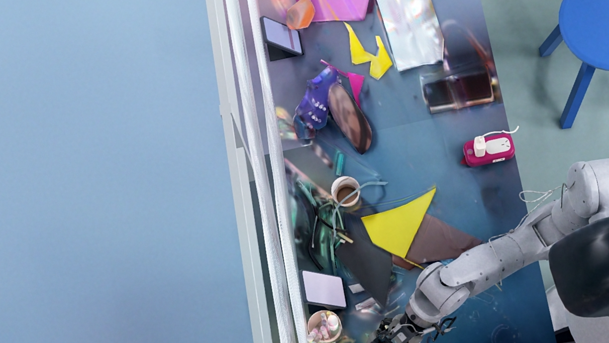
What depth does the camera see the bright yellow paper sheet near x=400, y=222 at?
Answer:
Roughly 3.11 m
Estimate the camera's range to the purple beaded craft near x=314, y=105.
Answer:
Roughly 3.16 m
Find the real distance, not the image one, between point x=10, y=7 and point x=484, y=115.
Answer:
Roughly 1.30 m
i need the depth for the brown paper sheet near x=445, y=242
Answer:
Roughly 3.09 m
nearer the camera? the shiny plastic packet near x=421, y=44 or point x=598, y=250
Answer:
Point x=598, y=250
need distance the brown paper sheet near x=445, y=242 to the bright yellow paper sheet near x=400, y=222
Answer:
Roughly 0.12 m
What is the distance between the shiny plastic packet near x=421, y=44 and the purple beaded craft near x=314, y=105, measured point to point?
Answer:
Roughly 0.34 m
